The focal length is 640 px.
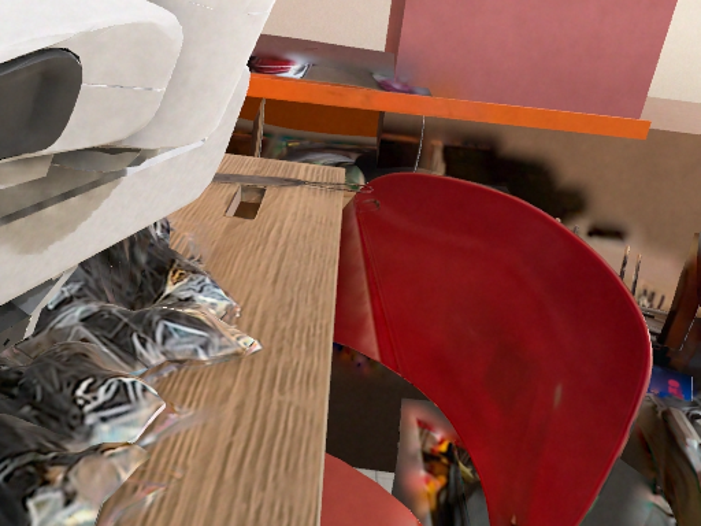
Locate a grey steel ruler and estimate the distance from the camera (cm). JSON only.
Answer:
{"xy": [255, 178], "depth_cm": 67.3}

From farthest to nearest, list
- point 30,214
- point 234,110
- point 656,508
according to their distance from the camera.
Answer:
point 656,508
point 234,110
point 30,214

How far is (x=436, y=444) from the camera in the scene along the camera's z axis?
3.320ft

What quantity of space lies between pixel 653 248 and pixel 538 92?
466mm

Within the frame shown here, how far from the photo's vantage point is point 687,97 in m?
1.63

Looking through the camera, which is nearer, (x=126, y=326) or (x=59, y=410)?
(x=59, y=410)

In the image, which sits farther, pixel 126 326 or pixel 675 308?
pixel 675 308

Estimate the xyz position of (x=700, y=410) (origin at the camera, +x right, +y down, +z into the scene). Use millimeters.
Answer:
(662, 279, 1207)

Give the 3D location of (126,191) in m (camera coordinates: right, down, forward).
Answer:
(-0.077, -0.025, 0.220)

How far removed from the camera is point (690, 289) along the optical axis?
3.720 ft

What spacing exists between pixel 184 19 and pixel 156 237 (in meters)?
0.32

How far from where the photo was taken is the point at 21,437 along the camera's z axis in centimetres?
27.2

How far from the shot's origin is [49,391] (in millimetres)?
300

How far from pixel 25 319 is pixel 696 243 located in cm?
112.4

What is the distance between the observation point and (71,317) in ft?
1.17

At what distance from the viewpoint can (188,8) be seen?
140 millimetres

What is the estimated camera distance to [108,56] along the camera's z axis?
131 mm

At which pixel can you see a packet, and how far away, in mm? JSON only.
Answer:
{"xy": [177, 319], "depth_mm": 370}

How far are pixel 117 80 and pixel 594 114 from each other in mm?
1147
